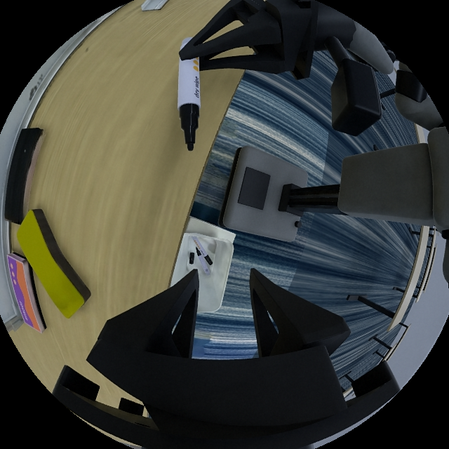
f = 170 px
> What up/down adjustment of the end effector, in its own frame, centers it on the white marker near <188, 66> in inches?
Up by 6.1 inches
> What up/down adjustment of the end effector, in its own frame, centers it on the point at <43, 230> in inches?
Up by 1.2 inches
> What up/down adjustment of the end effector, in its own frame, centers it on the point at <352, 197> in inches?
Up by 0.5 inches
> What up/down adjustment of the end effector, in its own frame, centers it on the point at <406, 216> in inches?
Up by 0.7 inches
> Along the gripper's axis, how far is the white marker near <188, 66> ahead of the jaws in inches?
1.3 inches
> left or right for the white marker near <188, 66>
Left
> How much left-right adjustment before the fingers are lined up with the point at <352, 197> in inches?
Right by 12.9 inches
> What is the remaining forward travel for the fingers to reach the point at <352, 197> in inches?
9.4 inches
